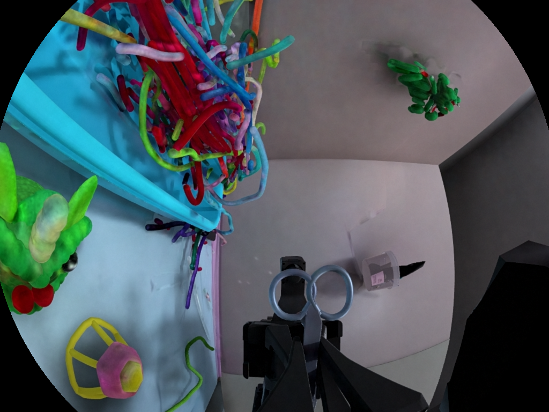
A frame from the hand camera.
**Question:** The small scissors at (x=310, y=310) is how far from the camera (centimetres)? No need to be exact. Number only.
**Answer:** 9

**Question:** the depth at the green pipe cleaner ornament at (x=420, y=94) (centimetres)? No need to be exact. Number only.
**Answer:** 21

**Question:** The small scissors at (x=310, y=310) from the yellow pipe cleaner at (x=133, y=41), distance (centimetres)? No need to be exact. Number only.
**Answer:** 21

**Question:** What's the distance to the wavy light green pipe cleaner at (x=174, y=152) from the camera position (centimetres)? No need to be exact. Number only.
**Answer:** 12

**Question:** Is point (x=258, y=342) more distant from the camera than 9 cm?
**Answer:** yes

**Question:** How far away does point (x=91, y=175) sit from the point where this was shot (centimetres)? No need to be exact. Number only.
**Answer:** 10

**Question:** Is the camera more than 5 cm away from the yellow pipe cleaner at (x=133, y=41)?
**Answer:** yes

